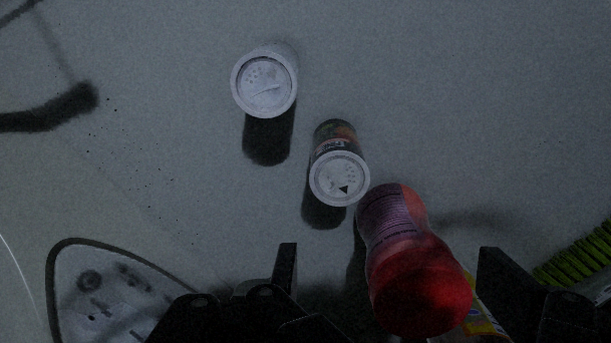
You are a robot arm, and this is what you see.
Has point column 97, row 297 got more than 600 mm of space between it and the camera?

no

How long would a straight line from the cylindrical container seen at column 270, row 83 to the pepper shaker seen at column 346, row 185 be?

86 mm

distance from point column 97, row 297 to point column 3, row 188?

116 mm

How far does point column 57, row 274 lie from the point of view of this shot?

310 mm

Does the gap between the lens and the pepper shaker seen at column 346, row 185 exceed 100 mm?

yes

